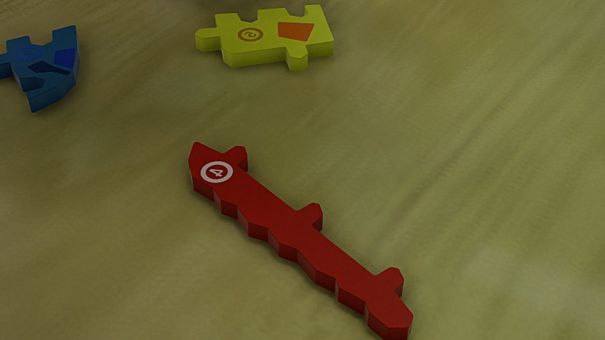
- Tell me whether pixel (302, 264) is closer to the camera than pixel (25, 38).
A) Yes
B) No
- A
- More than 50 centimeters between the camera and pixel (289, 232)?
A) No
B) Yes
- A
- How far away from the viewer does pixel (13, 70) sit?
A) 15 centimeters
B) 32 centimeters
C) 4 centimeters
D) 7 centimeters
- B
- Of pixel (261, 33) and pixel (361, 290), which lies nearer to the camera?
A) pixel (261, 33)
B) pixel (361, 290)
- B
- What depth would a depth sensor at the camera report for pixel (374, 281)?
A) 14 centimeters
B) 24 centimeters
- B
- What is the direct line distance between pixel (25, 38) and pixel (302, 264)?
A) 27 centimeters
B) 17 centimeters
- B
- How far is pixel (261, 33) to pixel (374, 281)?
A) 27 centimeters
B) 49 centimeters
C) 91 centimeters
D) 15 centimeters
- D
